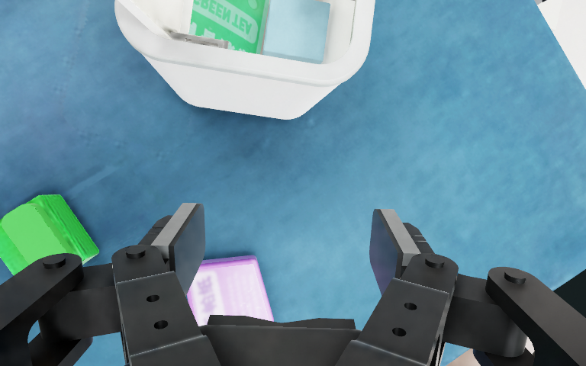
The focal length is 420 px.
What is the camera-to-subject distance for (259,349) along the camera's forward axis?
0.08 metres

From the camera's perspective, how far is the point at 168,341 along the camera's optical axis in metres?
0.07

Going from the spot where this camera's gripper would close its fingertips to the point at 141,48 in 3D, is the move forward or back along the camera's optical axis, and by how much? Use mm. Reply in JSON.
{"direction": "forward", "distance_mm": 64}

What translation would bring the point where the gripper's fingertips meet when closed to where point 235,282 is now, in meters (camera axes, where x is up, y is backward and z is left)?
(-0.069, -0.207, 0.048)

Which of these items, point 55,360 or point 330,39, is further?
point 330,39

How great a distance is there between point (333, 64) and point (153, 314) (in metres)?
0.18

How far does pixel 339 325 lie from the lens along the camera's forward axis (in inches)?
3.44

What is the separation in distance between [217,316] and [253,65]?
0.540ft

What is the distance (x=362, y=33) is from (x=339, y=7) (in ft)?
0.33

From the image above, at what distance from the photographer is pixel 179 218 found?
0.14 meters

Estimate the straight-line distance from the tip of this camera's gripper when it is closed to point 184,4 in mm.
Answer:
171

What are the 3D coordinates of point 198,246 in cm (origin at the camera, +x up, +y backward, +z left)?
(-2.3, -14.7, 3.3)

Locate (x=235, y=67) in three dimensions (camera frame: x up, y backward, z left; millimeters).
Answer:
(62, -224, 31)

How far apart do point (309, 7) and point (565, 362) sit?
0.32m

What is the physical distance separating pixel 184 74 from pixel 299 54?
12.2cm

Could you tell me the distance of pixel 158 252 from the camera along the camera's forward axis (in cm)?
11.1

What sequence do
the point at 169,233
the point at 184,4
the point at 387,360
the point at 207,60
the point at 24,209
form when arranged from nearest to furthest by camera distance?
the point at 387,360
the point at 169,233
the point at 207,60
the point at 184,4
the point at 24,209

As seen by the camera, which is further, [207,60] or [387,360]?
[207,60]

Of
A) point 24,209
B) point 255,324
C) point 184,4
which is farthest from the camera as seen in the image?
point 24,209

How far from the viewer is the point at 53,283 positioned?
0.314 feet

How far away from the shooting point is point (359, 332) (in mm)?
84

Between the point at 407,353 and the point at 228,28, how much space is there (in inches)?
13.29

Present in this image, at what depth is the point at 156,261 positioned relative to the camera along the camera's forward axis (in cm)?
10.7

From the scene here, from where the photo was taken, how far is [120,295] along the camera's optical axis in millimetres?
83

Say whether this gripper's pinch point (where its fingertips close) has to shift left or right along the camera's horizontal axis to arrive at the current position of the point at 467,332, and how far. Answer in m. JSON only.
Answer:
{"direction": "right", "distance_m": 0.046}

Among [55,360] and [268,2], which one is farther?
[268,2]

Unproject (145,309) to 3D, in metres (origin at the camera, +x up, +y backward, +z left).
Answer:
(-0.024, -0.079, 0.028)
